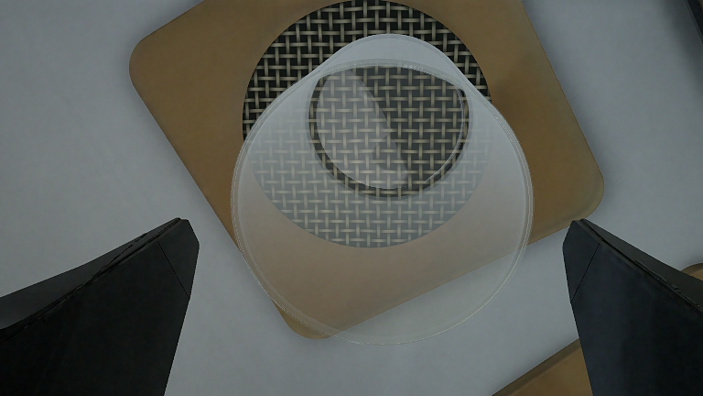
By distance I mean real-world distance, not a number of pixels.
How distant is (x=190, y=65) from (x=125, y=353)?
16.4 centimetres

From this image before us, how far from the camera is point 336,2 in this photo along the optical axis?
0.818 feet

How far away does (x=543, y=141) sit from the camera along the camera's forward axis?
26.0cm

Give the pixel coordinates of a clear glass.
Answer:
(366, 142)

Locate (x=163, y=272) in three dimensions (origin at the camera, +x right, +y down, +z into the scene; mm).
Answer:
(-39, 15, 135)

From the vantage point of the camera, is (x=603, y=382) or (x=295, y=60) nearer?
(x=603, y=382)

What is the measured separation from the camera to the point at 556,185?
0.867 feet

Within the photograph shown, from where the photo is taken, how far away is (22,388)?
89 millimetres

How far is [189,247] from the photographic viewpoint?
0.151 meters

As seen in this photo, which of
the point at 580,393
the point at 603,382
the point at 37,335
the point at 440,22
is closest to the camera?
the point at 37,335

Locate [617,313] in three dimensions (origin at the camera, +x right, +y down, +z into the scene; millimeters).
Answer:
(48, 21, 117)

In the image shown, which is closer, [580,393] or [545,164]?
[545,164]

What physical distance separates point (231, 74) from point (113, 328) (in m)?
0.163

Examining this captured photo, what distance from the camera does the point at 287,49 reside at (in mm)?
256

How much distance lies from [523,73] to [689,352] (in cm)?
17.7

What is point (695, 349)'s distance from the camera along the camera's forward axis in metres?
0.089

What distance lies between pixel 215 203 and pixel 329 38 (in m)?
0.084

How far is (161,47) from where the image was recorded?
0.259m
